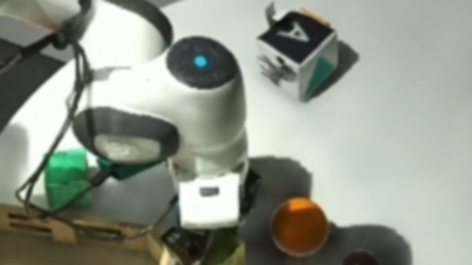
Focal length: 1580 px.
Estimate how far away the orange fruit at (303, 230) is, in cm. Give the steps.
Real size ≈ 7.1 cm
Endpoints: (279, 206), (320, 247)
Size in the image = √((320 - 279)² + (247 - 206)²) = 58 px
Distance from the camera = focal length · real size / size in the image = 1580 · 7.1 / 58 = 193.4 cm
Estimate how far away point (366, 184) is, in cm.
201.0
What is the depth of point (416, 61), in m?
2.120
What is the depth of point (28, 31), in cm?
304.5
